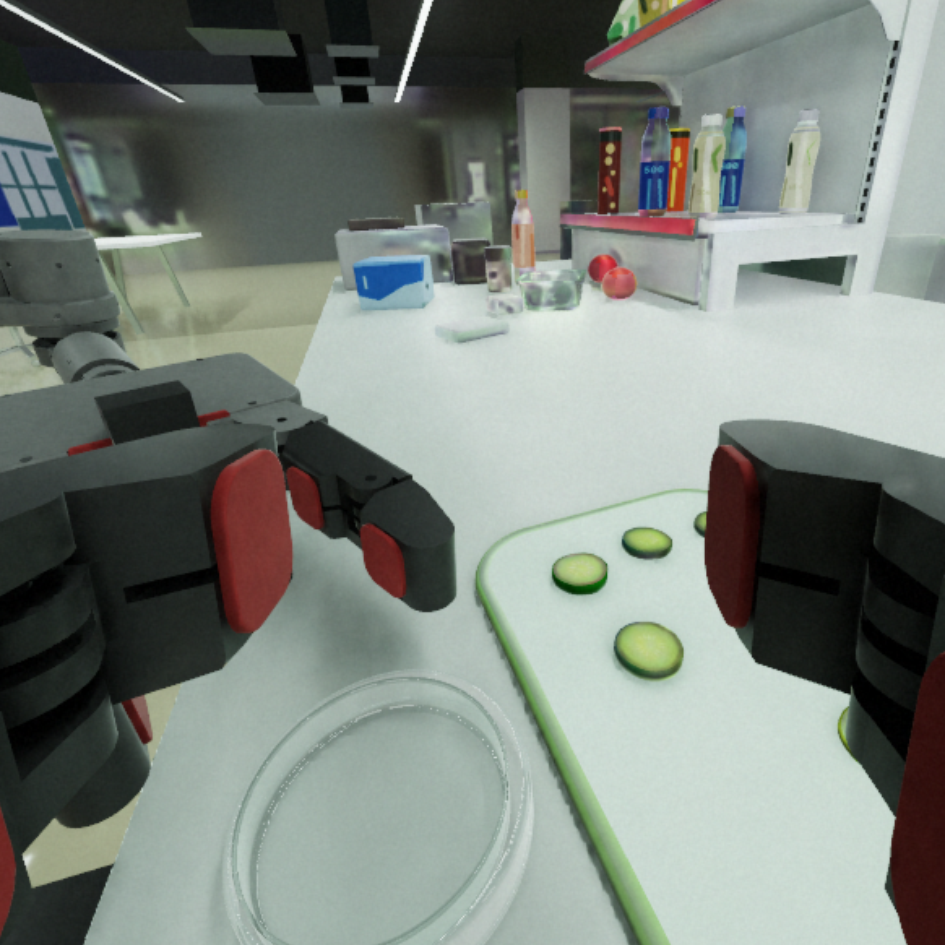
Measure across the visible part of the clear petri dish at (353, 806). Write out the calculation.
Actual span ≈ 10.4 cm
Edge pixels: (278, 738), (483, 944)
Apparent span = √((483 - 278)² + (944 - 738)²) = 291 px
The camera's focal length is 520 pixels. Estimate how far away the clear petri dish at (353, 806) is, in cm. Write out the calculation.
Depth = focal length × actual span / apparent span = 520 × 10.4 / 291 = 18.6 cm
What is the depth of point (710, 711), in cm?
23.0
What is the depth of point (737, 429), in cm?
12.0
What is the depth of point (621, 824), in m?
0.19
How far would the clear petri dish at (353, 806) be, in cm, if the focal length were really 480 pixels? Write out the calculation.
Depth = focal length × actual span / apparent span = 480 × 10.4 / 291 = 17.2 cm
